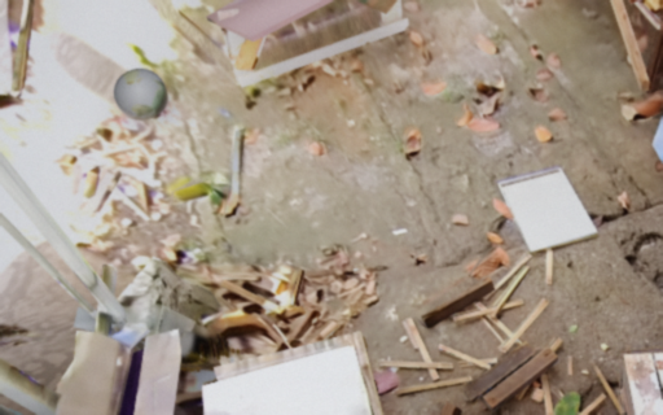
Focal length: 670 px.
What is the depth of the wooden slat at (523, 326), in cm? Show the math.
True span ≈ 27.5 cm
Edge pixels: (502, 351), (548, 299)
Span in pixels = sqrt((548 - 502)^2 + (351 - 299)^2) = 69 px
Depth = focal length * true span / span in pixels = 670 * 27.5 / 69 = 267.0 cm
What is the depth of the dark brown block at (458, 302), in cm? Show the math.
True span ≈ 30.9 cm
Edge pixels: (424, 322), (493, 282)
Span in pixels = sqrt((493 - 424)^2 + (322 - 282)^2) = 80 px
Depth = focal length * true span / span in pixels = 670 * 30.9 / 80 = 258.8 cm
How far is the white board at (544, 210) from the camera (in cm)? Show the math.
True span ≈ 27.4 cm
Edge pixels: (516, 220), (579, 200)
Span in pixels = sqrt((579 - 516)^2 + (220 - 200)^2) = 66 px
Depth = focal length * true span / span in pixels = 670 * 27.4 / 66 = 278.2 cm
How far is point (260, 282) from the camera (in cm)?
288.3
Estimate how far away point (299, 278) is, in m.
2.855
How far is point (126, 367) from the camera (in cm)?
229.9
